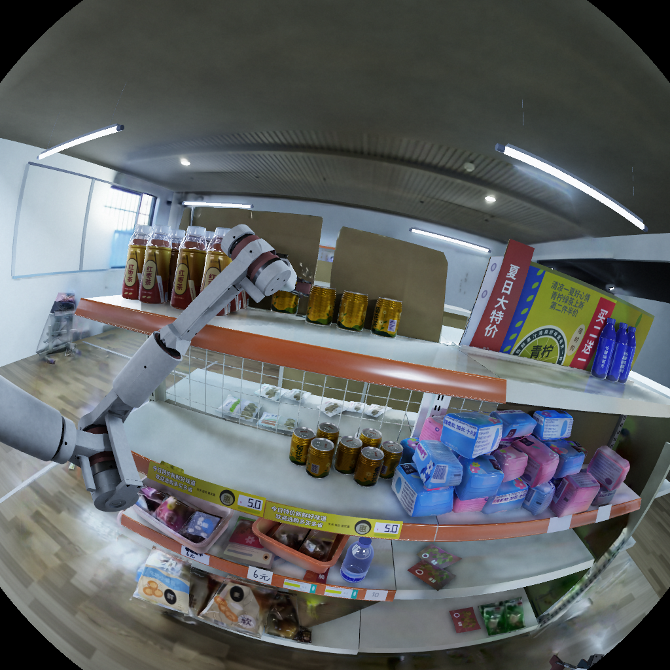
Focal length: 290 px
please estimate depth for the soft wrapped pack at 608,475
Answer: about 52.4 centimetres
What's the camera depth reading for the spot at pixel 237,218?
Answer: about 71.1 centimetres
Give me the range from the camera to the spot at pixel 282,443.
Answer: about 79.6 centimetres
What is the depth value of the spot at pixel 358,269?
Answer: about 72.2 centimetres
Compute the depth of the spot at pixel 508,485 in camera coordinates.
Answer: about 57.8 centimetres
